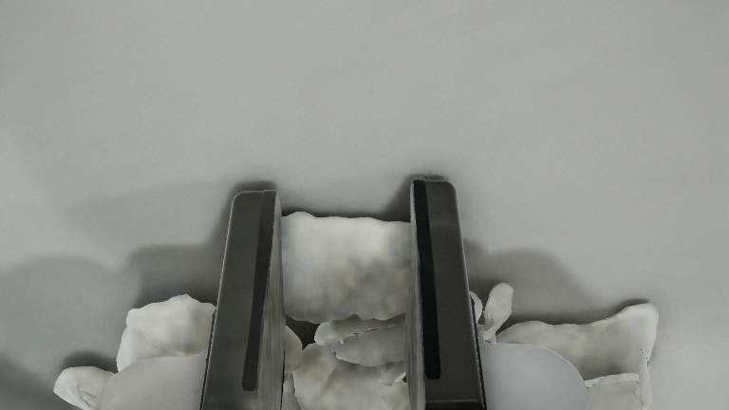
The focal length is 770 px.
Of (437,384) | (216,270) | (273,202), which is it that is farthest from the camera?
(216,270)

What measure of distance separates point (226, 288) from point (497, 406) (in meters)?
0.036

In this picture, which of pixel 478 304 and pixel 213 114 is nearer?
pixel 213 114

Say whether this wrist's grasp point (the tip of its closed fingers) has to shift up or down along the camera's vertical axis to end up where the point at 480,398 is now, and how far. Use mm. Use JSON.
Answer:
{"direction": "down", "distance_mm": 18}

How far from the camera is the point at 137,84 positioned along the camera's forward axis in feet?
0.331

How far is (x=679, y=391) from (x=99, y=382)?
0.376 ft

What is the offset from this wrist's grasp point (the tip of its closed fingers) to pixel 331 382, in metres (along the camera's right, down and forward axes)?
(-0.003, 0.027, 0.014)

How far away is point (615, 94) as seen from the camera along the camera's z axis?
0.102 metres

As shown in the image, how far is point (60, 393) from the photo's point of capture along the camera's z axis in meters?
0.150

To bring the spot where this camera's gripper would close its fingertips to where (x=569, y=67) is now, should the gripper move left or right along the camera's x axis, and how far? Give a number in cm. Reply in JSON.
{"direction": "right", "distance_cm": 2.9}

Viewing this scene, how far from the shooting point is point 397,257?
0.115 meters

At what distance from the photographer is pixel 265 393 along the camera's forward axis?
3.65 inches

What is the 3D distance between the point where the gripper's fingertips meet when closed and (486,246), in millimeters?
23

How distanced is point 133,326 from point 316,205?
0.037 meters

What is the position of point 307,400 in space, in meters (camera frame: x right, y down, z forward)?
(-0.010, 0.034, 0.132)

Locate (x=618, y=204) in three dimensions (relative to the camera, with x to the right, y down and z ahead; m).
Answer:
(0.039, 0.000, 0.117)

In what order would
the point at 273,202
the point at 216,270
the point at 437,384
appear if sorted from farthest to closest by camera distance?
1. the point at 216,270
2. the point at 273,202
3. the point at 437,384

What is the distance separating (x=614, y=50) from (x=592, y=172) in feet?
0.070

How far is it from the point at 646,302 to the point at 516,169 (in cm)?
4.2

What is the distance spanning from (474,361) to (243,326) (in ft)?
0.091

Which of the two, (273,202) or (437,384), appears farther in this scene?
(273,202)

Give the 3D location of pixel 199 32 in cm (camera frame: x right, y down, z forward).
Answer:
(-2.0, -2.1, 9.5)

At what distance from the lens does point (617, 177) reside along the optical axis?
113 millimetres

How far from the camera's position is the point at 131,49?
0.097 m

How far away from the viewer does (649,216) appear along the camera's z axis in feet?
0.391

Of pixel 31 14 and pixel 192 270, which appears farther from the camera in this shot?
pixel 192 270

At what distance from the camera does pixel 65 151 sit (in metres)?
0.109
